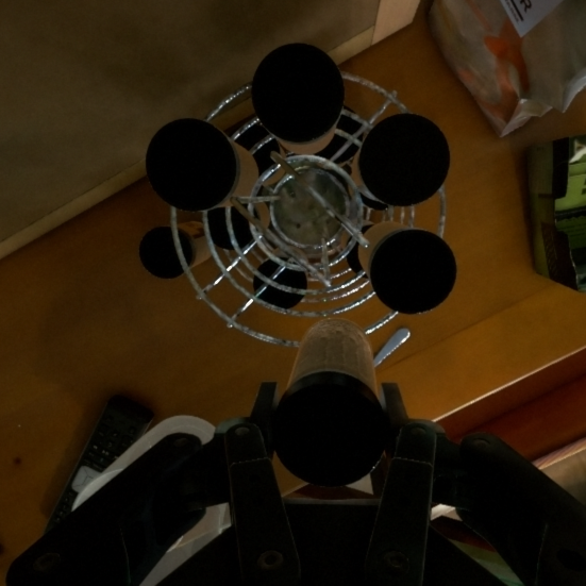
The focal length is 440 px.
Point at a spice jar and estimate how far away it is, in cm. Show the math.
Location: (195, 158)
Edges: (171, 205), (225, 135)
Apparent size = √((225 − 171)² + (205 − 135)²) = 88 px
Physical size ≈ 4.4 cm
Depth = focal length × physical size / apparent size = 440 × 4.4 / 88 = 22.0 cm
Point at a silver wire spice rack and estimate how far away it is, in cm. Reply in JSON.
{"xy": [303, 210], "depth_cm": 44.0}
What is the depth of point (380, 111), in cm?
29.8
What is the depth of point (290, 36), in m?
0.318
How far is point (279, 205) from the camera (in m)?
0.440
